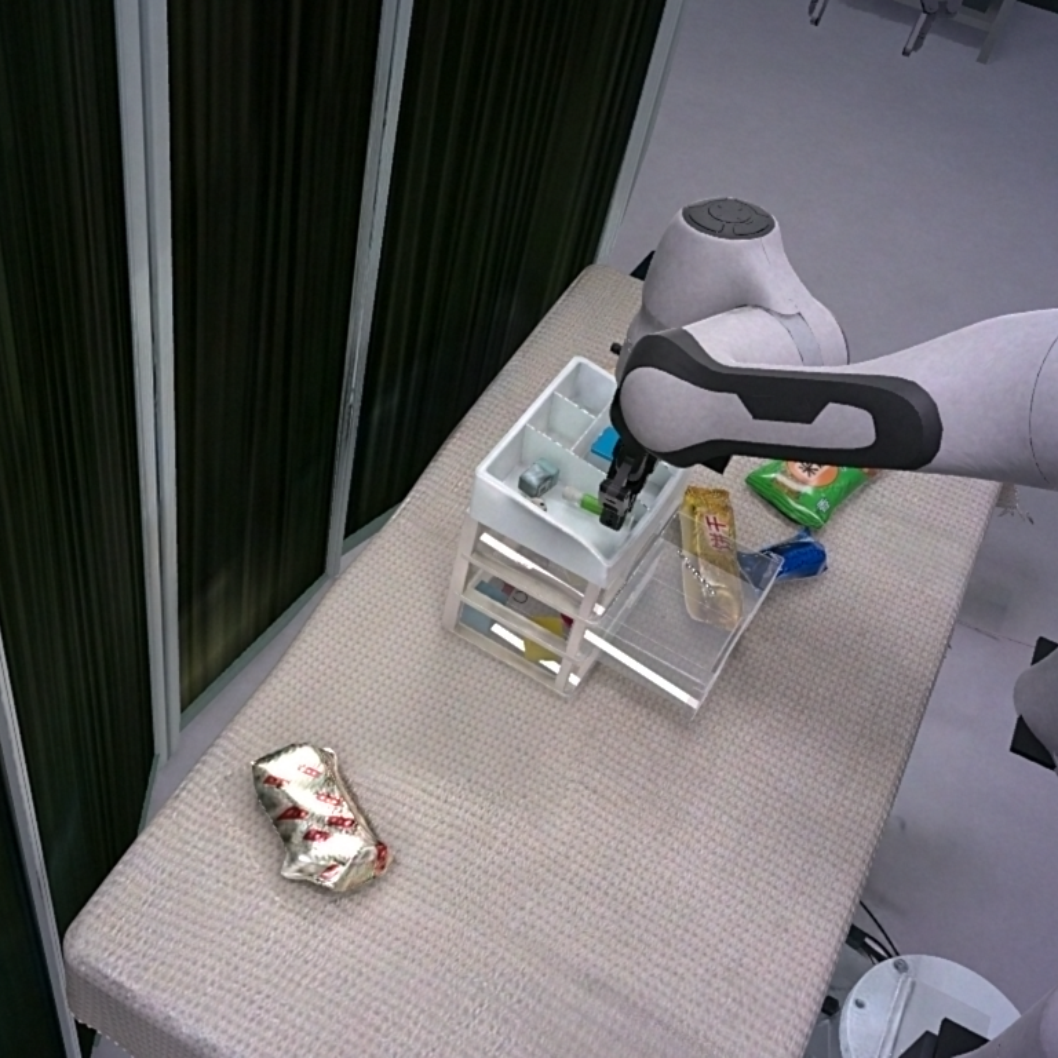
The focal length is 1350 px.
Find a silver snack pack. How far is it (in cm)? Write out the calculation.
Pixel: (314, 783)
Edge pixels: (272, 750), (351, 889)
Size in the image = sqrt((351 - 272)**2 + (889 - 750)**2) = 160 px
Actual size ~ 14.9 cm
Depth = focal length * actual size / size in the image = 1350 * 14.9 / 160 = 125.7 cm
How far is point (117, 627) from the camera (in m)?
1.604
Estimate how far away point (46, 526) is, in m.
1.171
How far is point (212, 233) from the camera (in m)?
1.516
